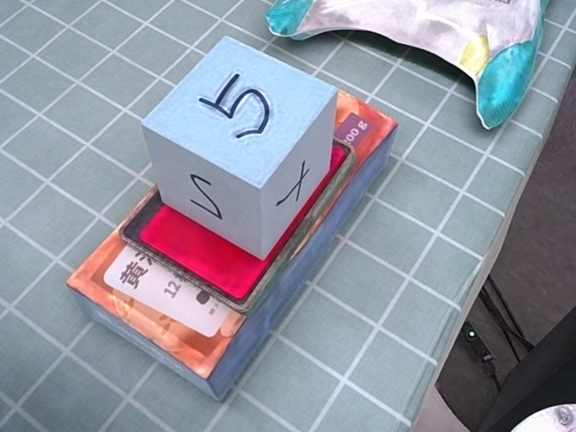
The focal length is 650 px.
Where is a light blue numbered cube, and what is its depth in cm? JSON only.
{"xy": [243, 152], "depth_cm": 29.5}
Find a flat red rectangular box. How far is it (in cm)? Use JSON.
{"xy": [232, 271], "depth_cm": 34.0}
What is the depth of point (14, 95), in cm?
48.0
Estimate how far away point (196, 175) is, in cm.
31.2
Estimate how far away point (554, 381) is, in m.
0.761
